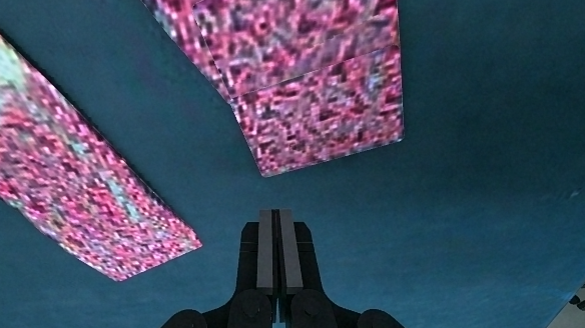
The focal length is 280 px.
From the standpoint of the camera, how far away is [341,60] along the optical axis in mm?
138

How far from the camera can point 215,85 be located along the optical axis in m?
0.139

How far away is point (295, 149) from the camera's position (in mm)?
165

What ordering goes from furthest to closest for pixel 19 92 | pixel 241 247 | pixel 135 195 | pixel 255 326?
pixel 135 195, pixel 19 92, pixel 241 247, pixel 255 326

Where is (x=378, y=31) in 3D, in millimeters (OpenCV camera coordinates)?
(39, -62, 132)

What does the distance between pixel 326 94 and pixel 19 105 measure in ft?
0.531

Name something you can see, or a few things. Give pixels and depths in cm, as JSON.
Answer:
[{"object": "pink speckled card", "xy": [287, 126], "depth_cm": 15.5}]

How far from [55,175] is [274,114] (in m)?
0.141

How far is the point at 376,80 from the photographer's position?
145mm

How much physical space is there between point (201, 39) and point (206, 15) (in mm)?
11

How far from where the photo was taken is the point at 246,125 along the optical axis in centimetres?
15.1

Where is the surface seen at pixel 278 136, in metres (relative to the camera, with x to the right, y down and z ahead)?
(-0.008, -0.016, 0.158)

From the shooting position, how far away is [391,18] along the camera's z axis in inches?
5.10

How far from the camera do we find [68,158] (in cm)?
15.2

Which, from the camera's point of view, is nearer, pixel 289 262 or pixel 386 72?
pixel 289 262

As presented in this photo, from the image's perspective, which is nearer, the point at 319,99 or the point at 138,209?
the point at 319,99

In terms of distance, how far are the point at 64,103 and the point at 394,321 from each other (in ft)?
0.569

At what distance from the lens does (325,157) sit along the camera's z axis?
0.171 metres
